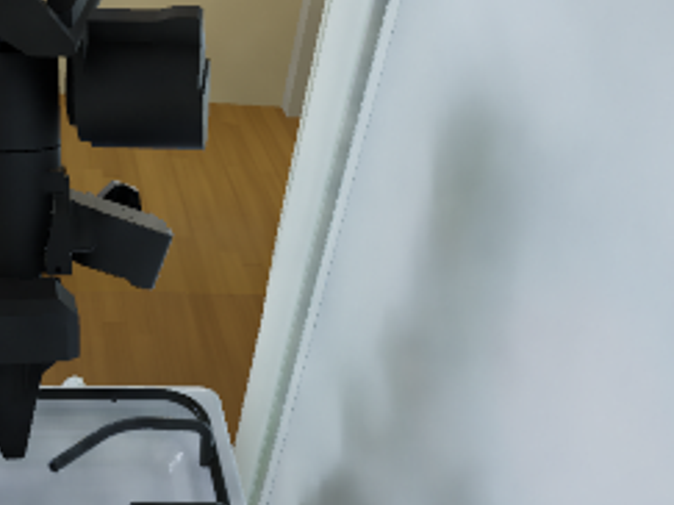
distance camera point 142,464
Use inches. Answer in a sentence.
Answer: Point 142,464 lies at roughly 21.3in from the camera.
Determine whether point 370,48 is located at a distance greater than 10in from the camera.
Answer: Yes.
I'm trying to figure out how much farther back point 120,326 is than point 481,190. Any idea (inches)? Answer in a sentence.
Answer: Along the optical axis, point 120,326 is offset behind point 481,190 by 66.4in.
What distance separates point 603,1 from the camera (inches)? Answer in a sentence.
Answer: The depth at point 603,1 is 14.6in.
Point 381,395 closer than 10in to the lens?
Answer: No.
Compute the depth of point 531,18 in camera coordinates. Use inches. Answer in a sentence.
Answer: Point 531,18 is at a depth of 16.4in.
